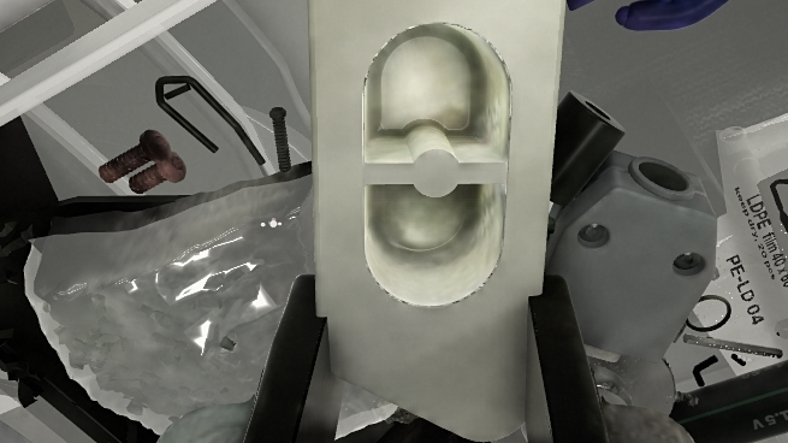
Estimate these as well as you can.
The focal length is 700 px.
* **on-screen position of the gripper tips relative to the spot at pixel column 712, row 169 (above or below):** Below.
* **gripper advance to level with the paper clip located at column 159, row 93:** 2.0 cm.
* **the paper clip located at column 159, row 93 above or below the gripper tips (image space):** Above.
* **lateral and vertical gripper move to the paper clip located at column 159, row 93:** Left 4.8 cm and up 3.3 cm.
